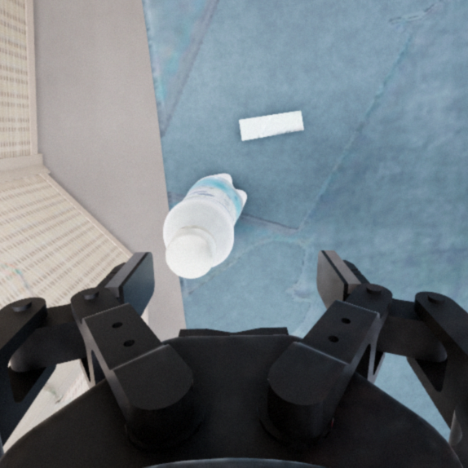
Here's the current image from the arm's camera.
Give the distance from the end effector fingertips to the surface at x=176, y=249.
Roughly 52 millimetres.
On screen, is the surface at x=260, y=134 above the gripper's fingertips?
Yes.
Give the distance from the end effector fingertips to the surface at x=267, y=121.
Roughly 204 millimetres.
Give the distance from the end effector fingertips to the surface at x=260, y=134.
Roughly 198 millimetres.
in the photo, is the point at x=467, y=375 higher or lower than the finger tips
Lower.
